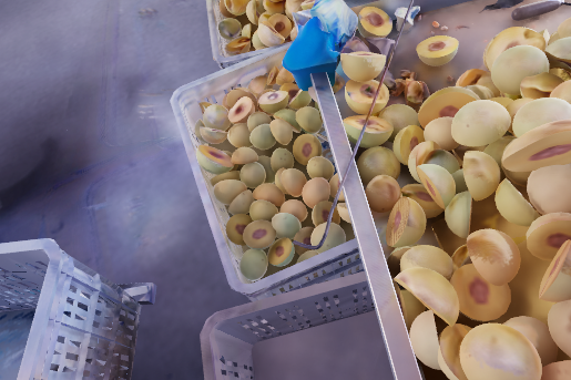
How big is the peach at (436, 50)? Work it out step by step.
Real span: about 6.4 cm
Opposite edges: (418, 55), (457, 45)
Apparent span = sqrt((457 - 418)^2 + (55 - 45)^2) = 40 px
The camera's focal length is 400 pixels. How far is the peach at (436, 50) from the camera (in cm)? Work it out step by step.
Depth = focal length * real span / apparent span = 400 * 6.4 / 40 = 64.0 cm
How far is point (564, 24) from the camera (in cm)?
55.0
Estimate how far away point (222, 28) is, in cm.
107.2
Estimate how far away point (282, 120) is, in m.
0.855
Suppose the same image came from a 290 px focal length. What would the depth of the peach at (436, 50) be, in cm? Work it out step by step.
Depth = focal length * real span / apparent span = 290 * 6.4 / 40 = 46.4 cm
